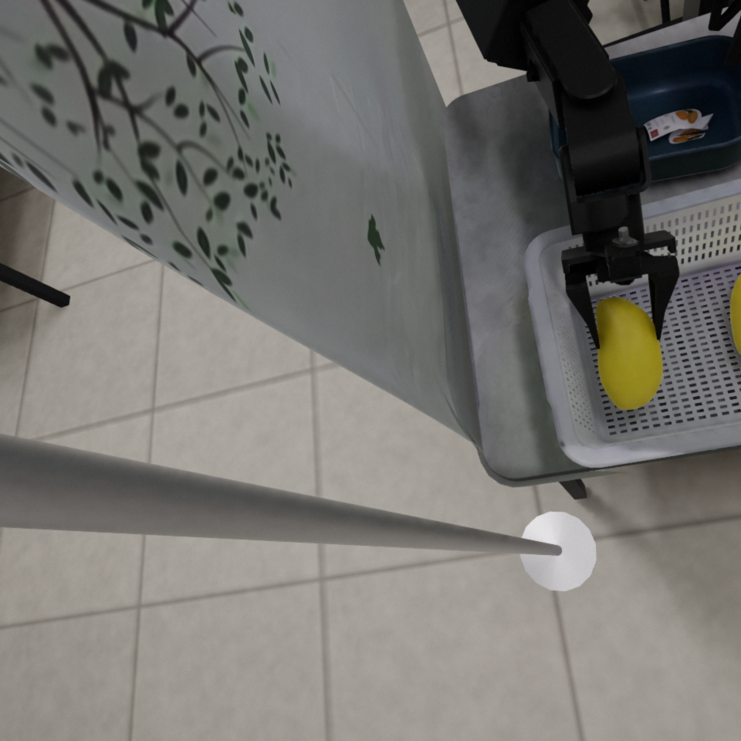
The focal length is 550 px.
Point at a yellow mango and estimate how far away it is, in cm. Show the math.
Pixel: (623, 348)
Endpoints: (627, 300), (631, 409)
Apparent span = √((631 − 627)² + (409 − 300)²) = 109 px
Physical span ≈ 11.2 cm
Depth = focal length × physical span / apparent span = 550 × 11.2 / 109 = 56.5 cm
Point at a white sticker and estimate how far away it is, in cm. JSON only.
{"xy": [660, 129], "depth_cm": 71.2}
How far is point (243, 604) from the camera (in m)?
1.496
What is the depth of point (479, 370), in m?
0.699
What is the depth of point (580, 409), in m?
0.583
